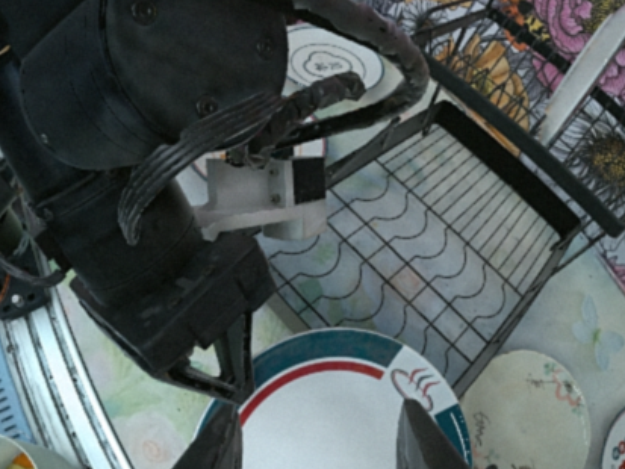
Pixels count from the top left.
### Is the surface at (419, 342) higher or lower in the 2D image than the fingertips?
higher

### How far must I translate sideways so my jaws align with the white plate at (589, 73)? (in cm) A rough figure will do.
20 right

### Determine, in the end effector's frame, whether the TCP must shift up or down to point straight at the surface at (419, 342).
down

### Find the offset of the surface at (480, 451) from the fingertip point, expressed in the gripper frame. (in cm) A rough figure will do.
18 right, 32 down, 19 forward

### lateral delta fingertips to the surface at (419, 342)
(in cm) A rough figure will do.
12 right

